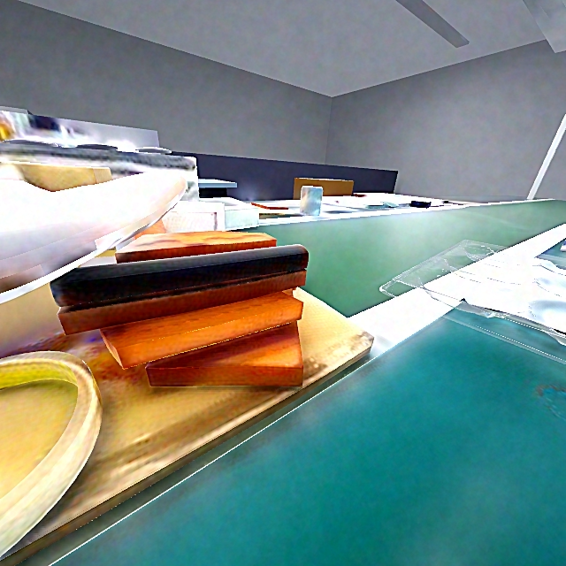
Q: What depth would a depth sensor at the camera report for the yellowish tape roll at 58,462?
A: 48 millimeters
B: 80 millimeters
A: B
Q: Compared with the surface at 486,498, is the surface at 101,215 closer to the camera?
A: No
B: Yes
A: A
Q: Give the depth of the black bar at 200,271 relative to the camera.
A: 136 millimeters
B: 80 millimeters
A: A
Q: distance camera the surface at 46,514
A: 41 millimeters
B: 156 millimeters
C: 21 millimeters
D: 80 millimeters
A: D
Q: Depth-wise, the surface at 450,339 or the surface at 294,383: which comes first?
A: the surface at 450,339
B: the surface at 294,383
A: B
